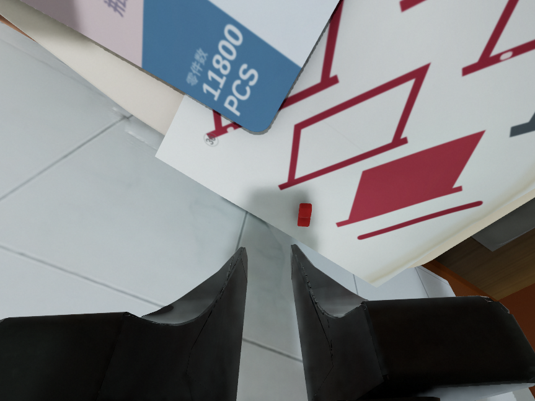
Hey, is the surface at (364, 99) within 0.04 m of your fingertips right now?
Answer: No.
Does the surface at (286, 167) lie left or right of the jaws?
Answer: From the hand's current position, the surface at (286, 167) is to the right.
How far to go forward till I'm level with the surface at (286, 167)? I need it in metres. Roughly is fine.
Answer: The axial distance from the jaws to the surface at (286, 167) is 0.05 m.
